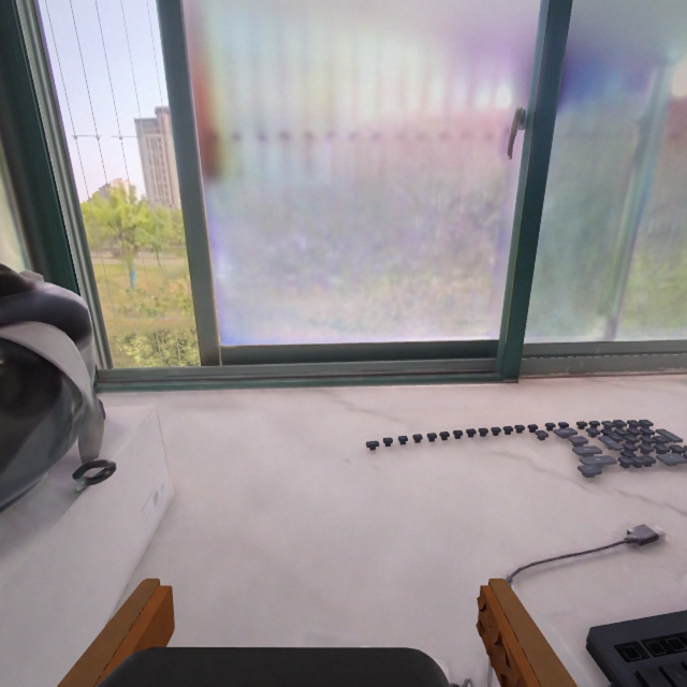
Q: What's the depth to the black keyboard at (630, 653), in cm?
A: 29.4cm
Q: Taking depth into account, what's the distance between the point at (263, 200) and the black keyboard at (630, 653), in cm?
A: 81.1cm
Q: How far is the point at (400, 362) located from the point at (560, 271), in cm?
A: 39.2cm
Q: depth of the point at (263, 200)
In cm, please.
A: 76.2cm
